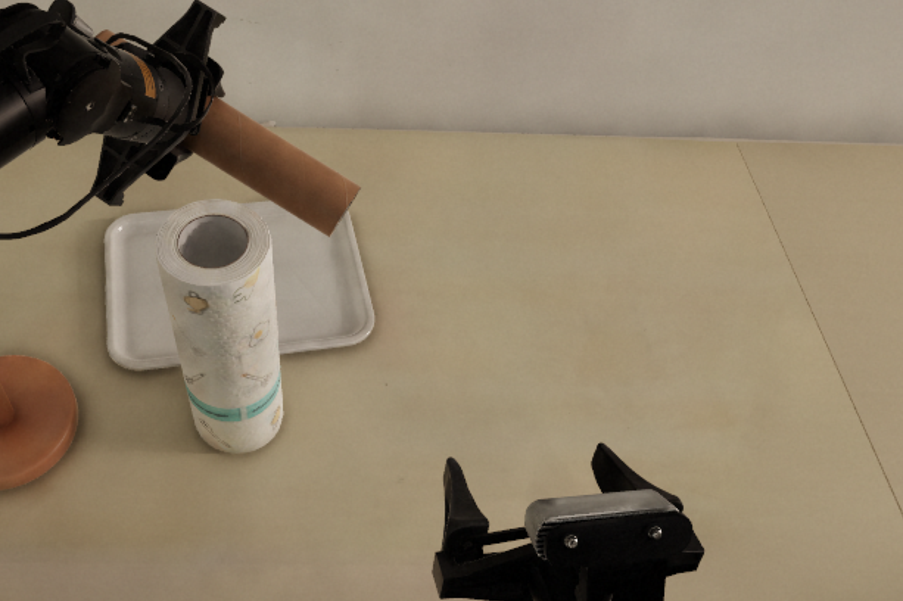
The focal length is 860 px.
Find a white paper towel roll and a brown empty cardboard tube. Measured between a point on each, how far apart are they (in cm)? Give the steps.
White paper towel roll: pixel (240, 324), depth ≈ 62.7 cm
Brown empty cardboard tube: pixel (227, 148), depth ≈ 69.8 cm
Difference in the image plane ≈ 14.2 cm
Depth difference = 69.8 − 62.7 = 7.1 cm
Total distance = √(difference in the image plane² + depth difference²) = √(14.2² + 7.1²) = 15.9 cm
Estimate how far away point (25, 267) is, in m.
0.894
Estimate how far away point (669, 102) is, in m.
1.019
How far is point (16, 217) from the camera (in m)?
0.934
